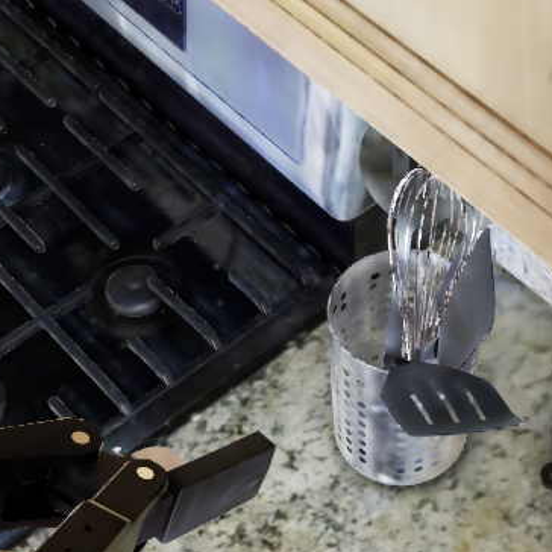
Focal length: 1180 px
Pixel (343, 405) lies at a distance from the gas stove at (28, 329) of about 33 centimeters.
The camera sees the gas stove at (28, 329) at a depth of 111 centimeters.
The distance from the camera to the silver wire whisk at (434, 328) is 92 centimeters.
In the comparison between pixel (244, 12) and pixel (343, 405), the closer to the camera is pixel (244, 12).
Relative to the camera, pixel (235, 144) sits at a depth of 117 centimeters.
